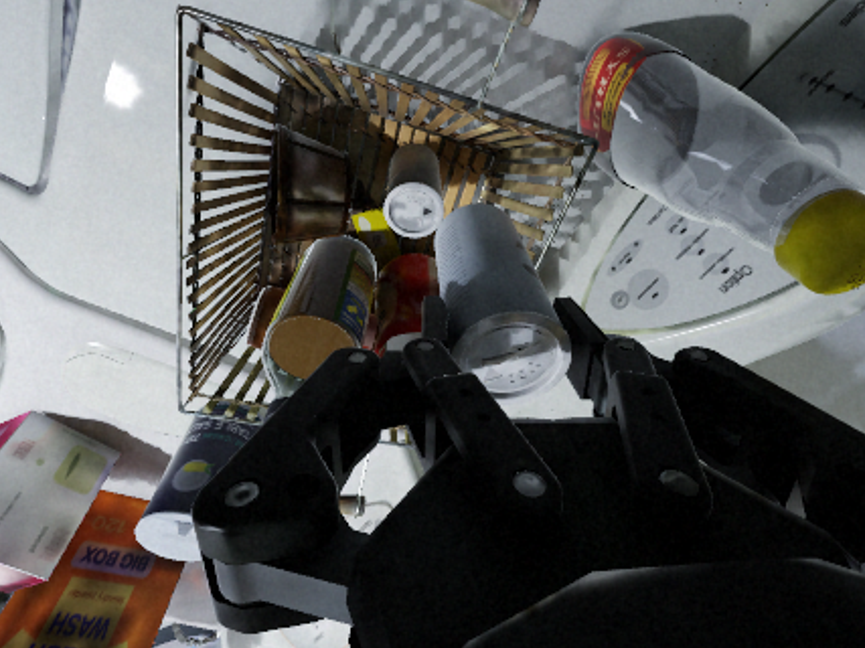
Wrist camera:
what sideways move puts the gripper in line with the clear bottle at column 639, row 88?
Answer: 105 millimetres to the right.
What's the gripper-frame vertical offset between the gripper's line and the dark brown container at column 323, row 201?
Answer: 13 millimetres up.
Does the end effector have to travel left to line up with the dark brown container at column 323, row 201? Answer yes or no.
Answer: Yes.
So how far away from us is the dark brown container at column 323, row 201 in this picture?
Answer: 325 millimetres.
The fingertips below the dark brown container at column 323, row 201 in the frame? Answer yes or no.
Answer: Yes.
